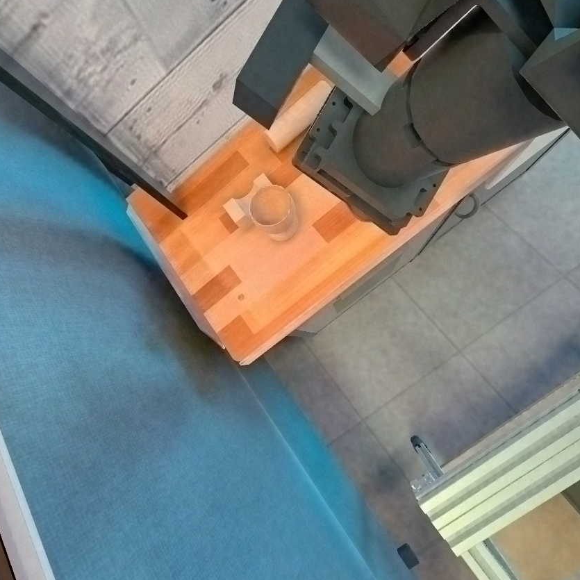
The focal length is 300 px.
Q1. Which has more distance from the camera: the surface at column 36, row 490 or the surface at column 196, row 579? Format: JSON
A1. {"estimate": "surface at column 196, row 579"}

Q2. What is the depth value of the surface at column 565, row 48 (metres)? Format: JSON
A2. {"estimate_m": 0.078}

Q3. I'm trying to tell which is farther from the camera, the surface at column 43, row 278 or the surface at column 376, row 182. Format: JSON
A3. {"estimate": "surface at column 43, row 278"}

